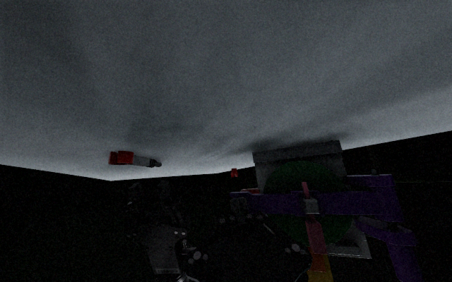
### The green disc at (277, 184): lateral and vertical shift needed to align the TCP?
Just 50 millimetres to the right and 14 millimetres up.

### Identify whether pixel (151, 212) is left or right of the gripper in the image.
Pixel (151, 212)? left.

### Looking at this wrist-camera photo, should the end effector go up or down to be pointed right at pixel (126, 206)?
It's down.

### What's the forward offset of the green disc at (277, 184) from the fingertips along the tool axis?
Approx. 9 millimetres.

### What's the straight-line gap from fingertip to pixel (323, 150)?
Distance is 127 millimetres.

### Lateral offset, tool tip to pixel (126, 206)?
Roughly 147 millimetres to the left for pixel (126, 206).

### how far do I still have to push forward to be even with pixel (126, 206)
Close to 17 millimetres.

